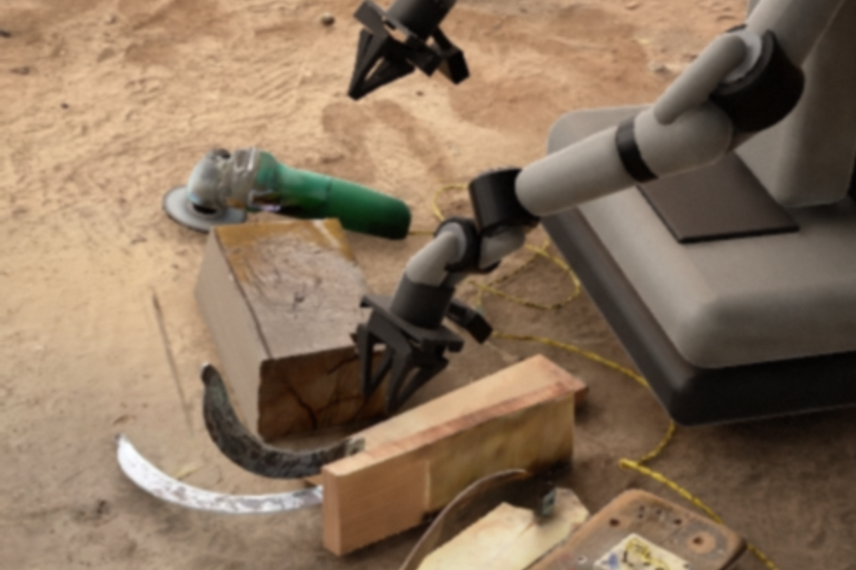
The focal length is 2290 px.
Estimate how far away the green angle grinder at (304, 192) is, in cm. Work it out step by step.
True size ≈ 27.5 cm
Endpoints: (173, 187), (390, 196)
Apparent size = √((390 − 173)² + (196 − 187)²) = 217 px
Distance from the camera = focal length × true size ÷ apparent size = 2290 × 27.5 ÷ 217 = 290.2 cm
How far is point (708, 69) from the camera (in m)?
2.142
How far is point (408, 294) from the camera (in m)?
2.327
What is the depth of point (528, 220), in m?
2.264
